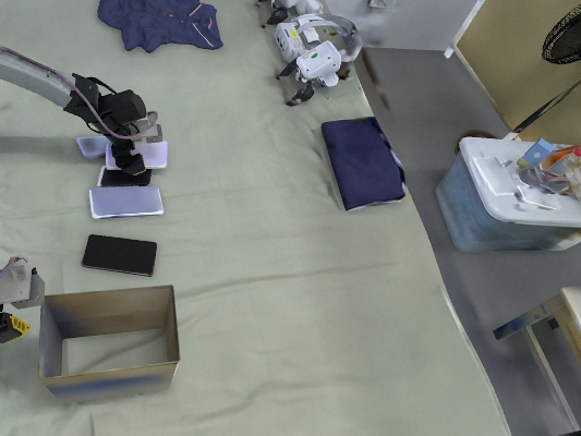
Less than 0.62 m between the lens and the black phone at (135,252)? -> Nope
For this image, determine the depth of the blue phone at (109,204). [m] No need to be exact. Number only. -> 1.3
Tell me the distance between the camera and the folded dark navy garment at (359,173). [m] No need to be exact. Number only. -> 1.5
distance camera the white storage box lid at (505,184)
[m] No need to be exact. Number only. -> 1.9
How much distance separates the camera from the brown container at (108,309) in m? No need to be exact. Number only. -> 1.0
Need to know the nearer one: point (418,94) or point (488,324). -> point (488,324)
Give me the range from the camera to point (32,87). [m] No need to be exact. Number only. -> 1.0
